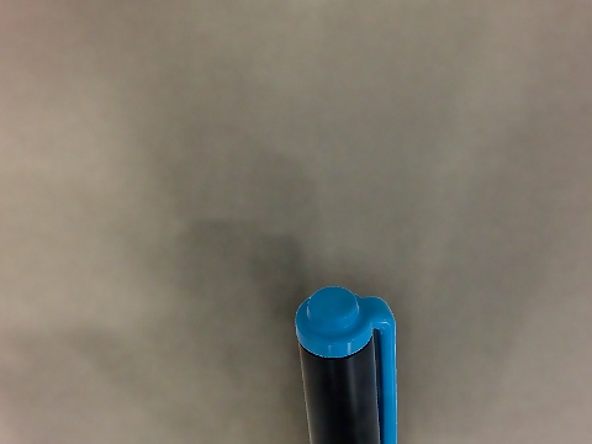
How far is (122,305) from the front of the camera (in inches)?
5.57

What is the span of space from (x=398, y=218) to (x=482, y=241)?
13 millimetres

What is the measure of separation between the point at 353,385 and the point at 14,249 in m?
0.053

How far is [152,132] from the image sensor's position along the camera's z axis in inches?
4.79

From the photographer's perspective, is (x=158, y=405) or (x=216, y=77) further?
(x=158, y=405)

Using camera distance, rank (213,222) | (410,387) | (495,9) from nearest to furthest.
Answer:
(495,9)
(213,222)
(410,387)

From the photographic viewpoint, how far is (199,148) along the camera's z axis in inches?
4.86

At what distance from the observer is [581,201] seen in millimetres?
130

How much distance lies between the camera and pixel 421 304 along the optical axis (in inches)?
5.58

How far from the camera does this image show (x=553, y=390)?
154mm

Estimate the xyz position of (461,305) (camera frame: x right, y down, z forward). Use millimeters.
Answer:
(25, 13, 142)

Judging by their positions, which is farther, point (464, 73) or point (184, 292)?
point (184, 292)

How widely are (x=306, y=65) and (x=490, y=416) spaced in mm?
75

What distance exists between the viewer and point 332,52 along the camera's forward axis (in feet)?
0.376

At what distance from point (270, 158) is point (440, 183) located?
0.024m

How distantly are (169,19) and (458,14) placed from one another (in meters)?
0.035

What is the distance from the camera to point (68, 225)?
13.1 centimetres

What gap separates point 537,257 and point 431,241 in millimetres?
16

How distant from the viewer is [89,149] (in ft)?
0.405

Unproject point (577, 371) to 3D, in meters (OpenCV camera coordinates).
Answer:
(0.046, 0.024, 0.151)

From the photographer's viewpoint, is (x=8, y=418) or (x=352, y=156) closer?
(x=352, y=156)

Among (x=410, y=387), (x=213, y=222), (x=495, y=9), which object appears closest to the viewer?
(x=495, y=9)

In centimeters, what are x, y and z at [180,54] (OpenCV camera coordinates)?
(-1.4, -2.1, 11.5)
